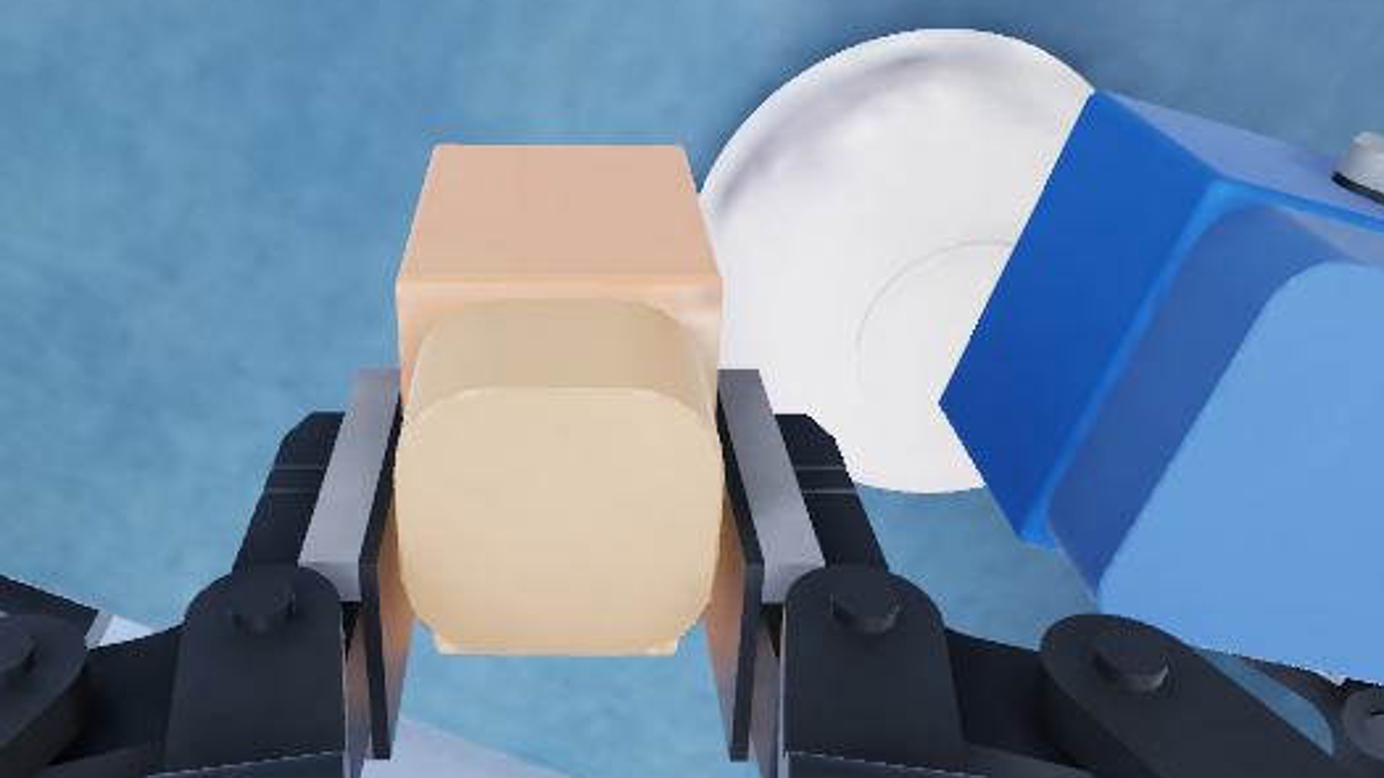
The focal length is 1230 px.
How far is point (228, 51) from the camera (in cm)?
30.6
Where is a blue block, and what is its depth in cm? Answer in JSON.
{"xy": [1240, 476], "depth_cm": 16.3}
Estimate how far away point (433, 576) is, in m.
0.107
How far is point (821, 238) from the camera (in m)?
0.271
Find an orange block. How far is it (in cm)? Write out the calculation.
Location: (586, 365)
Endpoints: (403, 399), (716, 399)
Size in the image = 716 - 403 = 313 px
Real size ≈ 2.7 cm
Distance = focal length · real size / size in the image = 1230 · 2.7 / 313 = 10.6 cm
